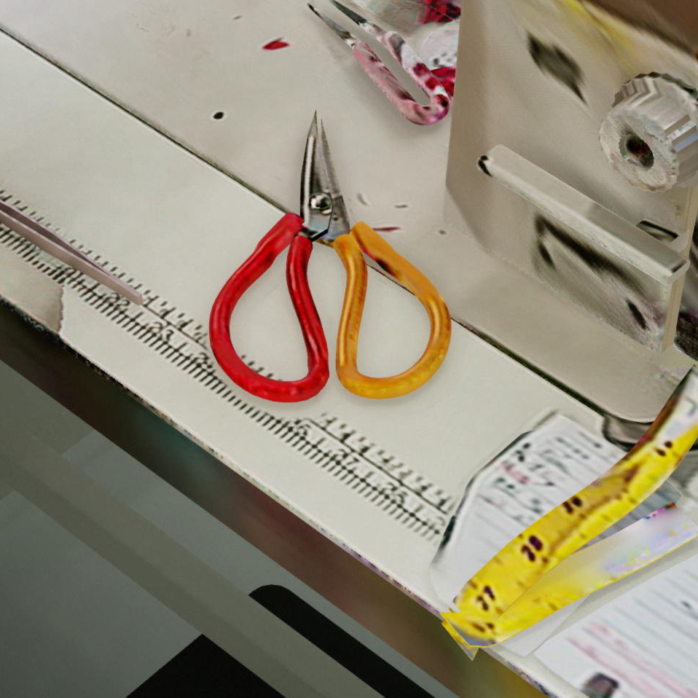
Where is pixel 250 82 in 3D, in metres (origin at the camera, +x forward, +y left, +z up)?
(1.112, 0.045, 0.121)

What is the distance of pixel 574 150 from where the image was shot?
3.154ft

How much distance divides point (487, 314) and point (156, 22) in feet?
0.789

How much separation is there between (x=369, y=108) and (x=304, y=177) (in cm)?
6.3

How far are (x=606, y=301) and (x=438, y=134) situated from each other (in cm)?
13.7

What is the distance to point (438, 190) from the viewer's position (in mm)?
1064

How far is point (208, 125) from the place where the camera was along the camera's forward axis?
1.092m

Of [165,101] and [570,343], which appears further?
[165,101]

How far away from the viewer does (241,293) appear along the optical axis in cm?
101.0

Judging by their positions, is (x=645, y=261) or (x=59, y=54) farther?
(x=59, y=54)

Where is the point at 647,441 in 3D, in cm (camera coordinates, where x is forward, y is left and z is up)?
(93.1, -11.4, -3.5)

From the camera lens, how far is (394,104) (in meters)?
1.096

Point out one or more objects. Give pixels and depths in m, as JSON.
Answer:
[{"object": "thread snips", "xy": [413, 67], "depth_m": 1.106}, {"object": "thin tweezers", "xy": [23, 221], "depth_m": 1.042}, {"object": "red-orange scissors", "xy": [329, 220], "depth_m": 1.038}, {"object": "sewing machine lever", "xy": [585, 216], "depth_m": 0.938}, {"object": "yellow measuring tape", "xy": [511, 597], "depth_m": 0.899}]

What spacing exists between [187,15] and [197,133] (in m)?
0.084

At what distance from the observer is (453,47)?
1.127m

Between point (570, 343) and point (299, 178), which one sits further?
point (299, 178)

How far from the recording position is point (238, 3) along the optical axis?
45.36 inches

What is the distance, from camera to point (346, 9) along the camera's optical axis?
1.140m
